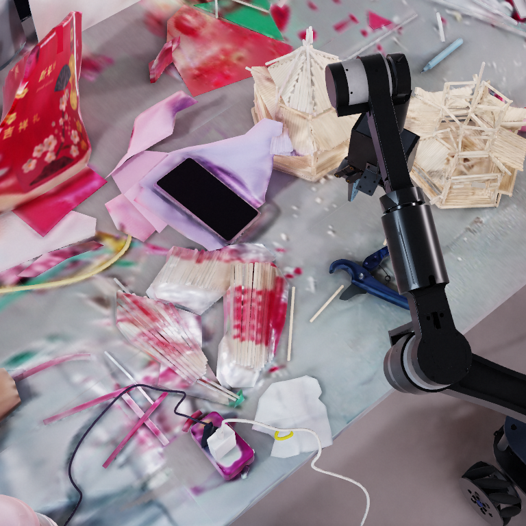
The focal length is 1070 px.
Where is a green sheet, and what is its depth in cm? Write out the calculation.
Location: (244, 12)
Endpoints: (217, 4), (278, 28)
Size in pixels = sqrt((278 - 217)^2 + (28 - 4)^2) = 66 px
Actual size: about 13.1 cm
Distance from the camera = focal length * actual size / size in pixels = 1070 * 13.1 / 66 = 212.4 cm
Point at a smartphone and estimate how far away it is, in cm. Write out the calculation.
Location: (228, 215)
Endpoints: (170, 170), (245, 230)
Size in pixels = sqrt((245 - 170)^2 + (230 - 170)^2) = 96 px
Actual size: about 16.6 cm
Distance from the camera = focal length * actual size / size in pixels = 1070 * 16.6 / 96 = 185.0 cm
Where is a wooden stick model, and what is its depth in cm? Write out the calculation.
Location: (472, 170)
Endpoints: (468, 81), (471, 207)
Size in pixels = sqrt((471 - 468)^2 + (207 - 81)^2) = 126 px
Actual size: about 22.2 cm
Distance from the camera = focal length * actual size / size in pixels = 1070 * 22.2 / 126 = 188.5 cm
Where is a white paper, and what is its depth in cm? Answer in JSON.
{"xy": [13, 231], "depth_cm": 184.4}
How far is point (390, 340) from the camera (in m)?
1.496
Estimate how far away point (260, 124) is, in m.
1.819
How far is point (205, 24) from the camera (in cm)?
205.7
